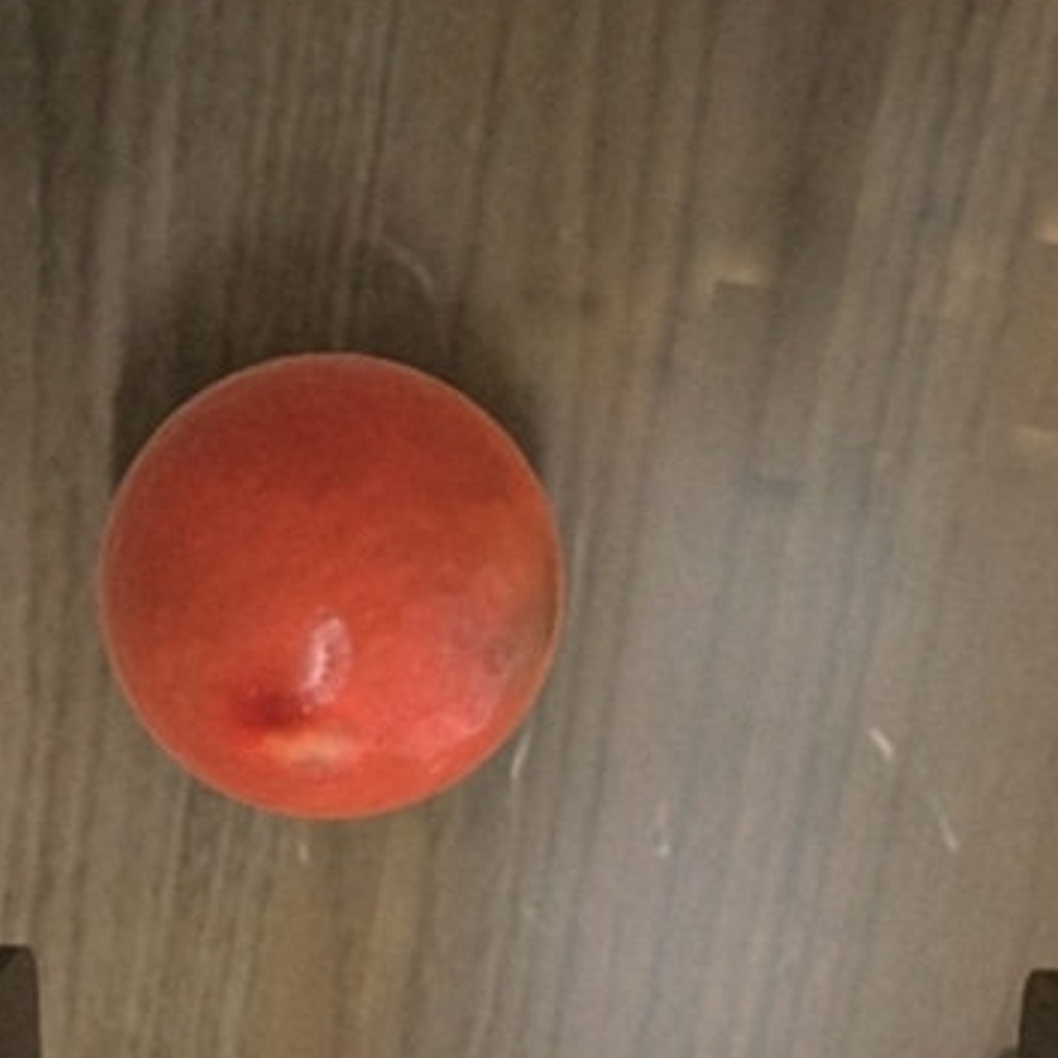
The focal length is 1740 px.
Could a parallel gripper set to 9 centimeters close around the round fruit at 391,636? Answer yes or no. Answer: Yes
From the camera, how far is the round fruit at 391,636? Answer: About 0.194 meters
